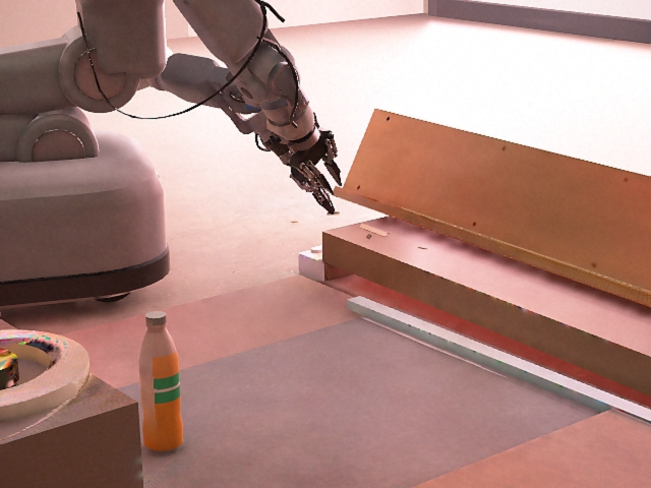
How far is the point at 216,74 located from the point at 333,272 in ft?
1.499

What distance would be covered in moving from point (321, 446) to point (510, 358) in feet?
1.319

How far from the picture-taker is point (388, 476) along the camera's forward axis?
5.364 ft

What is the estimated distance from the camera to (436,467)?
5.438 ft

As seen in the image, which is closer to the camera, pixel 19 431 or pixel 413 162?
pixel 19 431

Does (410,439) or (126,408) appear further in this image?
(410,439)

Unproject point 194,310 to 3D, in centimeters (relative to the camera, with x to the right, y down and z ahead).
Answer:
(-24.0, 12.2, 228.6)

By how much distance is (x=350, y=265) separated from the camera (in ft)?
7.876

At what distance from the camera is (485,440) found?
1731mm

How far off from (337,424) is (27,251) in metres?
0.734

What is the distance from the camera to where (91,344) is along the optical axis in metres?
2.133

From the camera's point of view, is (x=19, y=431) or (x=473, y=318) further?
(x=473, y=318)

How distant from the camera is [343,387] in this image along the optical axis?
6.283 feet

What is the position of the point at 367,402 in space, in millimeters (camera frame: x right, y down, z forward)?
(63, 237, 1863)

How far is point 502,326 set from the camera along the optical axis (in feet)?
6.834

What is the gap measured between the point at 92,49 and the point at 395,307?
0.745 m

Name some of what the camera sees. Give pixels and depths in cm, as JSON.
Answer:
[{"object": "orange drink bottle", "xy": [151, 363], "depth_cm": 167.0}, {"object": "large wooden panel", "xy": [423, 168], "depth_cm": 246.6}, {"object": "long thin strip", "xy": [353, 304], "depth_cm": 224.0}]

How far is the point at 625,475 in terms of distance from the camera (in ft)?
5.238
